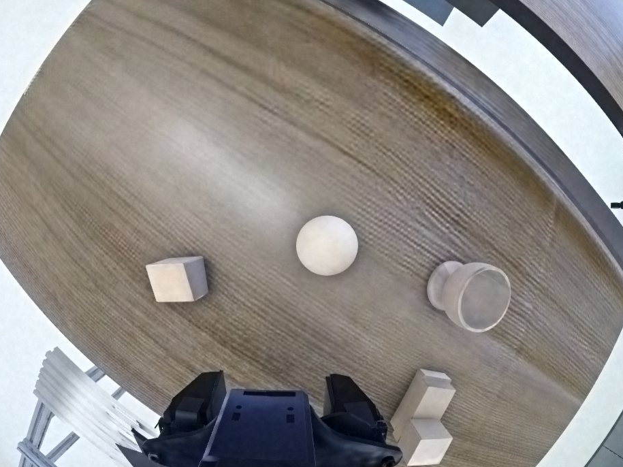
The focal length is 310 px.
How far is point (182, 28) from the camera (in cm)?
25.1
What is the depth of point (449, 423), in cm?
22.1
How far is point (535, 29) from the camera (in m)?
0.12
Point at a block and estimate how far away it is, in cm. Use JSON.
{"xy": [426, 437], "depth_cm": 16.6}
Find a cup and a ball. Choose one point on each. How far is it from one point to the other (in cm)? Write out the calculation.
Cup: at (484, 307), depth ≈ 19.3 cm
Ball: at (336, 248), depth ≈ 19.4 cm
Offset across the image ≈ 12.8 cm
Depth offset = 19.4 − 19.3 = 0.1 cm
Total distance = √(offset across the image² + depth offset²) = √(12.8² + 0.1²) = 12.8 cm
